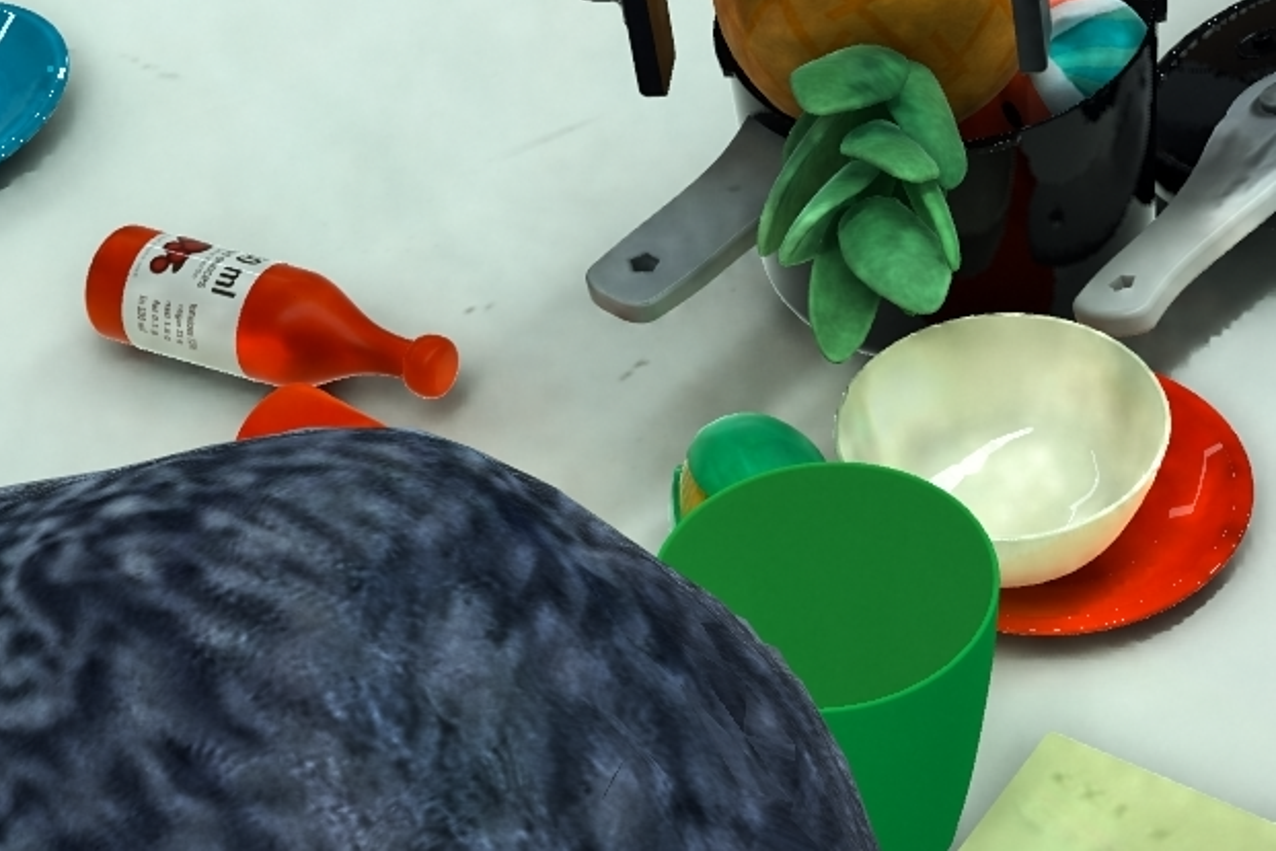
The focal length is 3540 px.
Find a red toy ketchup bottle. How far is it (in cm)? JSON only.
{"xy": [237, 292], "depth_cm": 96.1}
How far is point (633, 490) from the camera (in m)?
0.926
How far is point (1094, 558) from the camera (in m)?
0.864
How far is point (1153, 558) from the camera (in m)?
0.875
